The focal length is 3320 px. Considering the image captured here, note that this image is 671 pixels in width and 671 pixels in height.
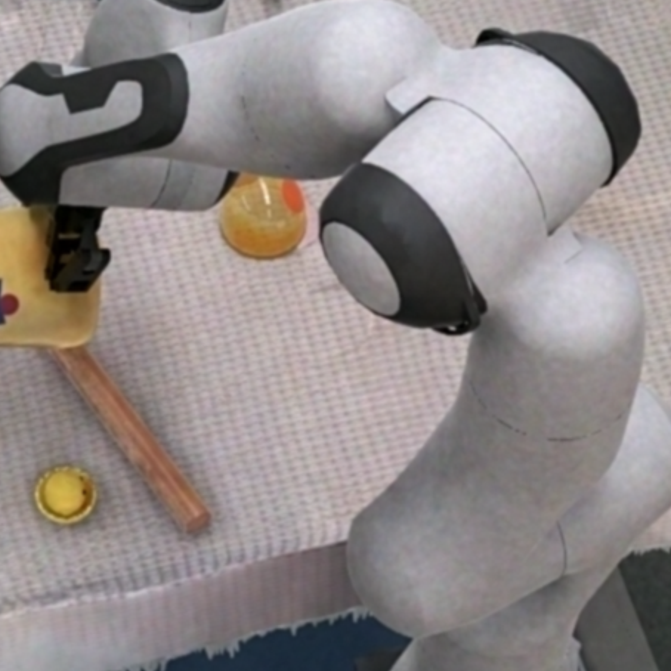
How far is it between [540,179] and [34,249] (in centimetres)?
67.3

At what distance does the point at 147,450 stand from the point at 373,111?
675mm

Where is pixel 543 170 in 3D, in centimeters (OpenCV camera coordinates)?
(12.4, -9.8, 198.2)

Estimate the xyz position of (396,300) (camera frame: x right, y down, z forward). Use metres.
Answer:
(0.036, -0.021, 1.972)

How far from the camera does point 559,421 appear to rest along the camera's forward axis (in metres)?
2.055

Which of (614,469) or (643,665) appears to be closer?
(614,469)

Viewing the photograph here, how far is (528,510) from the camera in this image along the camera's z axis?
2148 mm

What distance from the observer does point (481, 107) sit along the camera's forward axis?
6.516 feet

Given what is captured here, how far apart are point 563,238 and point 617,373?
0.297 ft

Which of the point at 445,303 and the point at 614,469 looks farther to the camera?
the point at 614,469

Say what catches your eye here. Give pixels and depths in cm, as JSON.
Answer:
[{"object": "brown wooden stick", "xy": [124, 421], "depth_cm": 264.5}]

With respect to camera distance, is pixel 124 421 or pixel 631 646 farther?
pixel 631 646

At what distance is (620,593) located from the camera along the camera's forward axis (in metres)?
3.414

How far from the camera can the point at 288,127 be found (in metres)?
2.062

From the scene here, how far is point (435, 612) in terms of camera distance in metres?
2.204

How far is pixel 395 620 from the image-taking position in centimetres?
221.7

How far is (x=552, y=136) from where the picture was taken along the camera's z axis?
1.986 m

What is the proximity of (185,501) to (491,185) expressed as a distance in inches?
28.04
